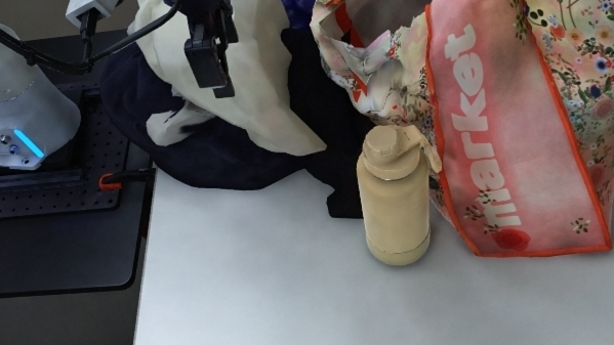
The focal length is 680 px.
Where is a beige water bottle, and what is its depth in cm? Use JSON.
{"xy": [384, 219], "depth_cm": 88.4}
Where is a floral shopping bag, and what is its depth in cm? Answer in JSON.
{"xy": [504, 53], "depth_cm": 84.1}
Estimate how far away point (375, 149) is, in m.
0.798
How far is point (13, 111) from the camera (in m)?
1.139
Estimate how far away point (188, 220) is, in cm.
108.3
